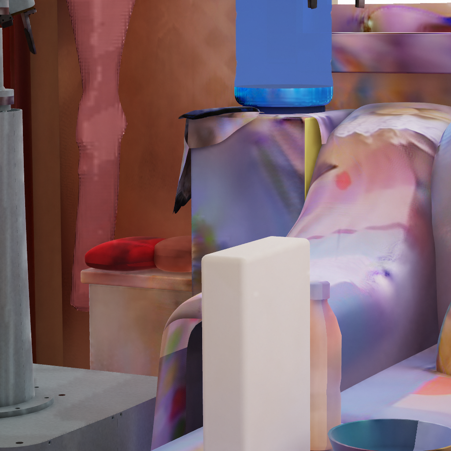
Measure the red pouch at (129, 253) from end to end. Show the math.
True span ≈ 14.8 cm
Opposite edges: (85, 253), (154, 253)
Apparent span = 154 − 85 = 69 px
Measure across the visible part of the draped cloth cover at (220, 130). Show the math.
True span ≈ 4.8 cm
Opposite edges: (219, 117), (222, 140)
Apparent span = √((222 − 219)² + (140 − 117)²) = 23 px
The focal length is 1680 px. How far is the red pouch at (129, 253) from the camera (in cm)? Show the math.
Distance = focal length × true span ÷ apparent span = 1680 × 14.8 ÷ 69 = 360.3 cm
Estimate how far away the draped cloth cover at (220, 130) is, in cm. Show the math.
Distance = focal length × true span ÷ apparent span = 1680 × 4.8 ÷ 23 = 350.6 cm
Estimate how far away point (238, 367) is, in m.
1.97
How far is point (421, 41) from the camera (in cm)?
344.2
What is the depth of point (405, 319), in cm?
305.7
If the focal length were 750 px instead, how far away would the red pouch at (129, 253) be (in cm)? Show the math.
Distance = focal length × true span ÷ apparent span = 750 × 14.8 ÷ 69 = 160.9 cm
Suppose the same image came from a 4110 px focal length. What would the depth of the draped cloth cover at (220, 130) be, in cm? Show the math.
Distance = focal length × true span ÷ apparent span = 4110 × 4.8 ÷ 23 = 857.7 cm
